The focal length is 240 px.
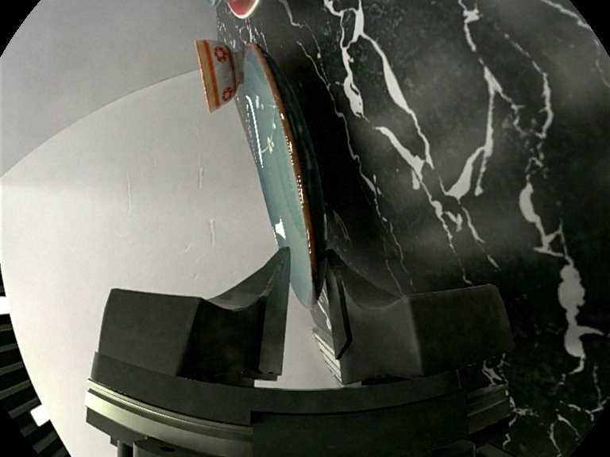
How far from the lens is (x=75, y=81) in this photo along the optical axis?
0.320 metres

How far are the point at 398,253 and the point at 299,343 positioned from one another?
1.441ft

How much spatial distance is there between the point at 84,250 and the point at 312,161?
63.5cm

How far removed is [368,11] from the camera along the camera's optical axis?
2.48 inches

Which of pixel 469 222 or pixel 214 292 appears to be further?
pixel 214 292

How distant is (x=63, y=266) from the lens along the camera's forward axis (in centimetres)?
39.3

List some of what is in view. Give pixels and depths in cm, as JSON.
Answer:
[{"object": "dark teal plate", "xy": [282, 189], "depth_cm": 25.1}, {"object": "orange bowl", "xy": [214, 64], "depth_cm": 22.6}]

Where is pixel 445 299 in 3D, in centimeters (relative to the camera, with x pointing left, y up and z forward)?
(-2.3, -1.1, 3.3)

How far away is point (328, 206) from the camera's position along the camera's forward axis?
0.174 meters

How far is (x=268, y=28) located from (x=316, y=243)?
18.8 cm

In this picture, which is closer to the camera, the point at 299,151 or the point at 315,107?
the point at 299,151

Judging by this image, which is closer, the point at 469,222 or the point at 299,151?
the point at 469,222

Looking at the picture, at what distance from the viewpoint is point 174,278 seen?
0.451 meters

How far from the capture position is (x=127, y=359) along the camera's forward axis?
26 millimetres

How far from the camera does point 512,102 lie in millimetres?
37

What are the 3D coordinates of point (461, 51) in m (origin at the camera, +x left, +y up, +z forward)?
(-0.042, 0.048, 0.043)

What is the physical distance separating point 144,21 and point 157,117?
256 millimetres

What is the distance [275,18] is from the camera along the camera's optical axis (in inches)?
5.30
